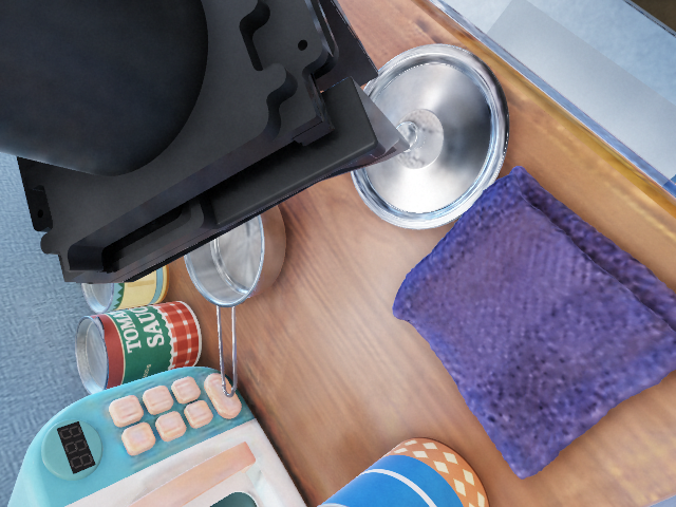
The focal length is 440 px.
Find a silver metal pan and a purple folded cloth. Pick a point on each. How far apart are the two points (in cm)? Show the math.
Silver metal pan: pixel (248, 261), depth ≈ 34.6 cm
Purple folded cloth: pixel (599, 318), depth ≈ 18.6 cm
Difference in the image plane ≈ 18.3 cm
Depth difference = 34.6 − 18.6 = 16.0 cm
Distance = √(difference in the image plane² + depth difference²) = √(18.3² + 16.0²) = 24.3 cm
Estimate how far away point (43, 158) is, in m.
0.095
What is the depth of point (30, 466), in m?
0.251
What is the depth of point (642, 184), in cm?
18.3
